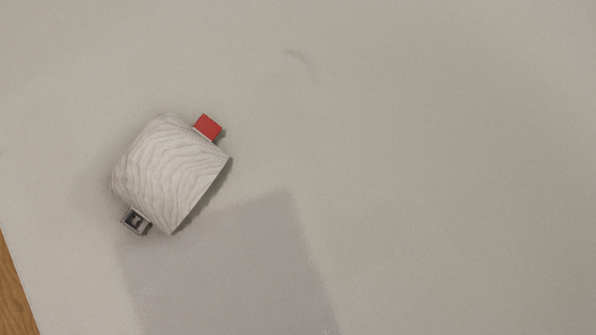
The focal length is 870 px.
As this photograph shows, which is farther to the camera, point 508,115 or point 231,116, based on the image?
point 508,115

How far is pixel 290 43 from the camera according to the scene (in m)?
0.763

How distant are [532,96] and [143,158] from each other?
0.374 meters

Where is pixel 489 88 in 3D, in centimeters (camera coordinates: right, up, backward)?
(17.6, 7.3, -80.9)

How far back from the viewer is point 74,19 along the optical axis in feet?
2.349

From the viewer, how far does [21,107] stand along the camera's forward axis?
69.5cm

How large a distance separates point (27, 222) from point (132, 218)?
0.083 m

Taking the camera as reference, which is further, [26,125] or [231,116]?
[231,116]

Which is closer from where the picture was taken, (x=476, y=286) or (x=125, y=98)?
(x=125, y=98)

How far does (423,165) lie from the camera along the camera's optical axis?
780 mm

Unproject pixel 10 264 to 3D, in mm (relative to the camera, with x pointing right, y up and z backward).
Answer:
(-254, -85, -760)

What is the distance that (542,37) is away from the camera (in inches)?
32.70

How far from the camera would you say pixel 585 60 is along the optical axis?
840mm

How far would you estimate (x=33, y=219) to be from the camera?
685 millimetres

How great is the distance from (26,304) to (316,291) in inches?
10.10

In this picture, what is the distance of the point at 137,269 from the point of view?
27.59 inches

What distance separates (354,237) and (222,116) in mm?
154
